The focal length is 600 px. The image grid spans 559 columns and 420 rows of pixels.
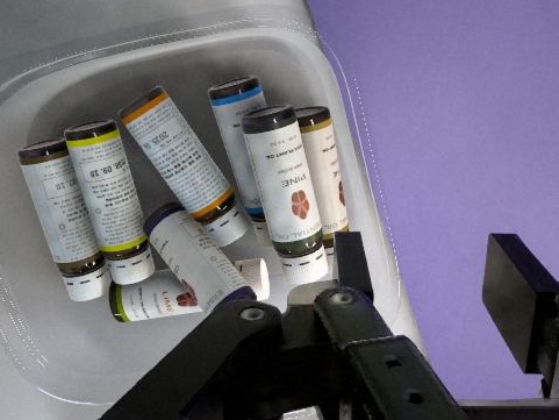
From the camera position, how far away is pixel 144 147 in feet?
0.909

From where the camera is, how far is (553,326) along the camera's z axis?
12.5 centimetres

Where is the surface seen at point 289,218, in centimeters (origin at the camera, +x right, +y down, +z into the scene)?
(0.5, 0.4, 26.0)

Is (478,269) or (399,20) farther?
(478,269)

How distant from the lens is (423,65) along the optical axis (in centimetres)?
27.6

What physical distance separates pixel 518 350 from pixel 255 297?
154mm

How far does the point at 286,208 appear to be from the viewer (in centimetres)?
25.8

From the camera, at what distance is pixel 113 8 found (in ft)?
0.917

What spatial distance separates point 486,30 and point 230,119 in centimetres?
12.2

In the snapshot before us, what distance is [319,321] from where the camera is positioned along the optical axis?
12.0cm

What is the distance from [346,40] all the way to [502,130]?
8.7cm

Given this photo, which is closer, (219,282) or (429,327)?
(219,282)

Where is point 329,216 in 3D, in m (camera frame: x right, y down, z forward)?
(0.024, 0.003, 0.281)

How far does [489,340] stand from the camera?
0.326 metres

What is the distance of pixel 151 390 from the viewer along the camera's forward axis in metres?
0.096

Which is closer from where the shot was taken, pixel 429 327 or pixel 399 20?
pixel 399 20

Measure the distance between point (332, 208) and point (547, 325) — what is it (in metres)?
0.158

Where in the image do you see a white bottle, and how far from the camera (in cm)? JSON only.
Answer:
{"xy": [117, 232], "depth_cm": 29.0}
